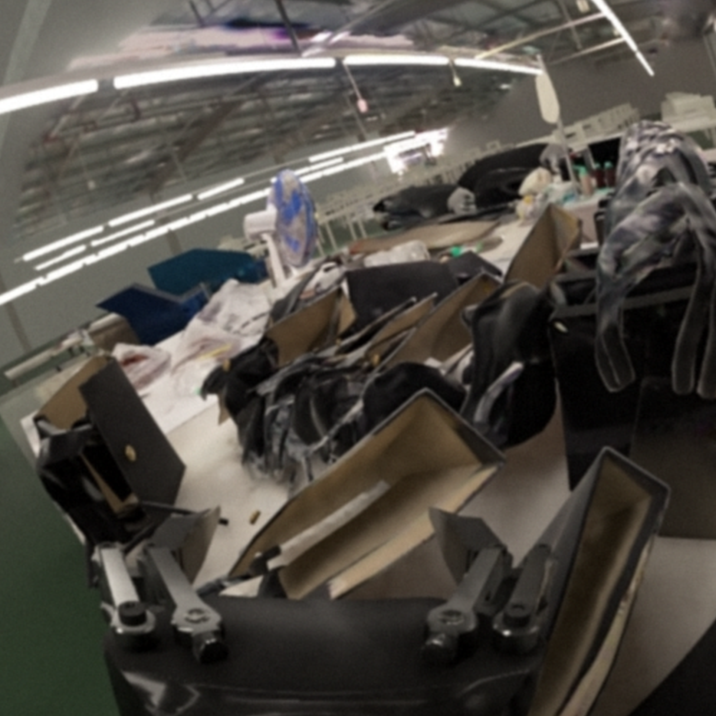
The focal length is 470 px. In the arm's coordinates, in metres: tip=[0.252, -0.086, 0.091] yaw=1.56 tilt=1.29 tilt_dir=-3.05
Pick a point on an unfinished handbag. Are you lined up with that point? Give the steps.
Unfinished handbag: pixel (327, 430)
Where the gripper would land, going straight down: (402, 657)
Gap right in the image ≈ -0.043 m
Gap up in the image ≈ 0.313 m
Image right, in the arm's axes = (cos(yaw), sin(yaw)) = (cos(1.56), sin(1.56)) = (0.011, 1.000)
Image up, in the arm's axes = (-sin(yaw), cos(yaw)) = (-1.000, 0.011)
Move = gap right × image right + gap up × image up = -0.043 × (0.011, 1.000) + 0.313 × (-1.000, 0.011) = (-0.313, -0.040) m
New position = tip + move = (0.252, -0.086) + (-0.313, -0.040) = (-0.061, -0.126) m
Distance to move = √((-0.313)² + (-0.040)²) = 0.316 m
Lined up (within 0.02 m)? 0.316 ≥ 0.02, so no
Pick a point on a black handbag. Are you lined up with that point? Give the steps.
Black handbag: pixel (430, 467)
Where the gripper would land, going straight down: (402, 657)
Gap right in the image ≈ 0.052 m
Gap up in the image ≈ 0.171 m
Image right, in the arm's axes = (cos(yaw), sin(yaw)) = (cos(1.56), sin(1.56)) = (0.011, 1.000)
Image up, in the arm's axes = (-sin(yaw), cos(yaw)) = (-1.000, 0.011)
Move = gap right × image right + gap up × image up = 0.052 × (0.011, 1.000) + 0.171 × (-1.000, 0.011) = (-0.170, 0.054) m
New position = tip + move = (0.252, -0.086) + (-0.170, 0.054) = (0.082, -0.032) m
Distance to move = √((-0.170)² + 0.054²) = 0.178 m
Lined up (within 0.02 m)? 0.178 ≥ 0.02, so no
